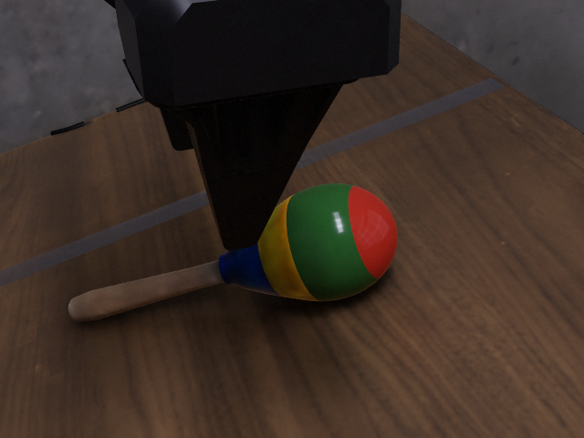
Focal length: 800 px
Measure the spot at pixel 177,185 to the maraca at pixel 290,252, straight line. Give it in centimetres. About 20.9 cm
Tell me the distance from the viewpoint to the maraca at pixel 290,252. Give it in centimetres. About 37.4 cm
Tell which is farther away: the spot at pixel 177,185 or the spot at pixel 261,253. The spot at pixel 177,185
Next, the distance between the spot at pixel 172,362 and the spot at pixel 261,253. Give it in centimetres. About 7.3 cm
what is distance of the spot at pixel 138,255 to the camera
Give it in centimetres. About 49.8 cm
